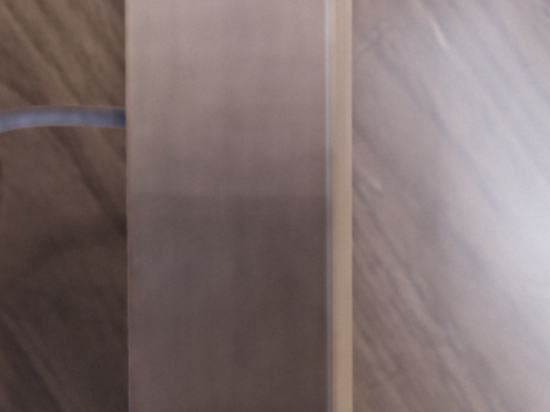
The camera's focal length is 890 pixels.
The wooden bar at pixel <222, 280> has a depth from the camera of 106 mm.
Pixel <330, 173> appears at a camera distance of 103 mm.
From the look of it, pixel <355, 225> is 198 mm from the camera.
The direct distance between pixel <460, 110> and pixel <464, 198> works out to 20 mm.
The camera sees pixel <464, 198> at a depth of 196 mm.
Between pixel <460, 110> and pixel <213, 23>, the one more in the foreground is pixel <213, 23>.
